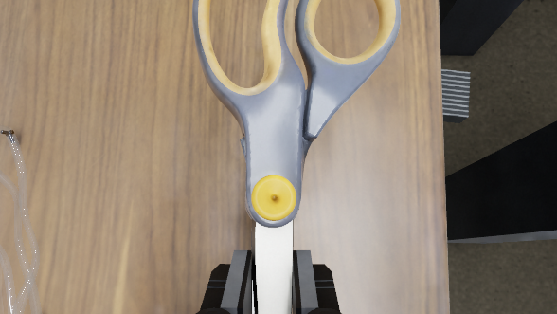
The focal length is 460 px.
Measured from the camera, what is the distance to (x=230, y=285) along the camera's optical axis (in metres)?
0.148

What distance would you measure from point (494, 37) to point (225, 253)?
1205 mm

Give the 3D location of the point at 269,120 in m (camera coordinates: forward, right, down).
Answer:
(0.172, -0.003, -0.013)

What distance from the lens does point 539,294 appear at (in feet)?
3.678

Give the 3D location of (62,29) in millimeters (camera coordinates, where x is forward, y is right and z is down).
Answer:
(350, -161, -95)

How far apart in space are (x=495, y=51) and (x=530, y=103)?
0.552ft

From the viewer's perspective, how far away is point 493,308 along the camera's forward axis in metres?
1.117

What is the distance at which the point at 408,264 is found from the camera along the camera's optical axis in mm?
308

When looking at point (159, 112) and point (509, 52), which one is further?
point (509, 52)

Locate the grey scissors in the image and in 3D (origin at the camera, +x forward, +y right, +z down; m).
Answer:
(276, 111), at (0.173, -0.001, -0.017)

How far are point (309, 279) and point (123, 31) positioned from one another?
269 mm

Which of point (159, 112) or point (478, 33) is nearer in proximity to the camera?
point (159, 112)

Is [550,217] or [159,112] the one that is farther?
[550,217]

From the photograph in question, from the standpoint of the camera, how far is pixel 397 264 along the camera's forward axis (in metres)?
0.308

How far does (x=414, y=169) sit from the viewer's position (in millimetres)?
321

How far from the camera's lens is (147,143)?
330 mm

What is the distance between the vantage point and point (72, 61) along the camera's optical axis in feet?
1.129

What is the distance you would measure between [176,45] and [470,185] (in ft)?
2.355
